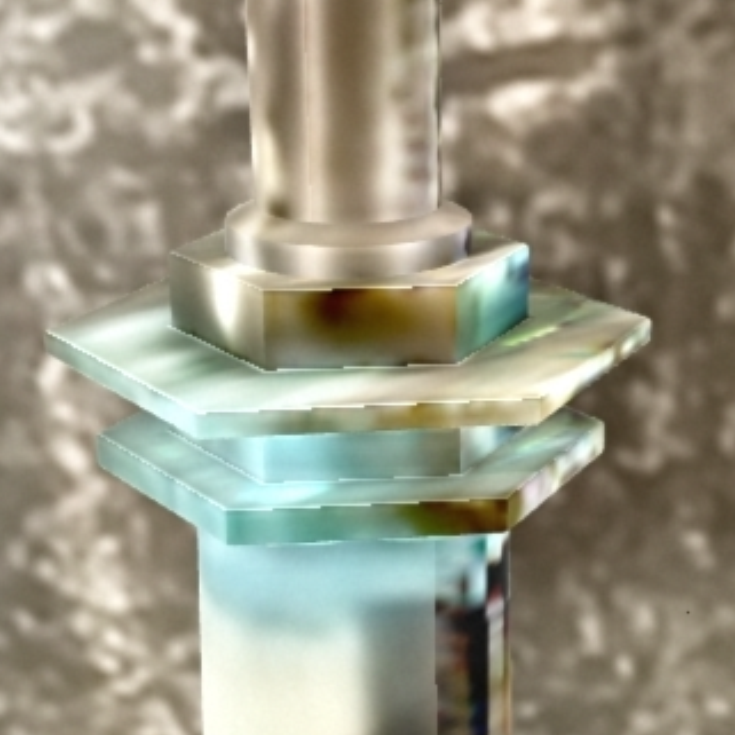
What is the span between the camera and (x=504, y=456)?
13.7 cm

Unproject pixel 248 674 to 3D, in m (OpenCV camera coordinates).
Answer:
(-0.008, 0.021, 0.140)

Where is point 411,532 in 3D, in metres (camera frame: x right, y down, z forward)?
(0.003, 0.010, 0.130)

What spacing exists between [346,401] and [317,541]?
1.0cm

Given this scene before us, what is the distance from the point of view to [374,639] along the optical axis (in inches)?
5.37

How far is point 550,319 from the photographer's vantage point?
0.466 feet

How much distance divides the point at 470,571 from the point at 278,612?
0.013 m

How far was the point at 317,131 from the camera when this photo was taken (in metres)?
0.131

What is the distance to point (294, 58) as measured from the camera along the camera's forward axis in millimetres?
131

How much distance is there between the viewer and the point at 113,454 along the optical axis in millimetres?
141

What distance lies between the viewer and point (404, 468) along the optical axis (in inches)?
5.24

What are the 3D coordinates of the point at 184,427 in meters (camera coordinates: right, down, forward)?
(-0.011, 0.004, 0.125)

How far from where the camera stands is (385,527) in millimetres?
130

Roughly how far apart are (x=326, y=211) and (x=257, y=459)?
0.053ft

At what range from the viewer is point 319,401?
12.5 cm

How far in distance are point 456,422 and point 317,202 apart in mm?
18
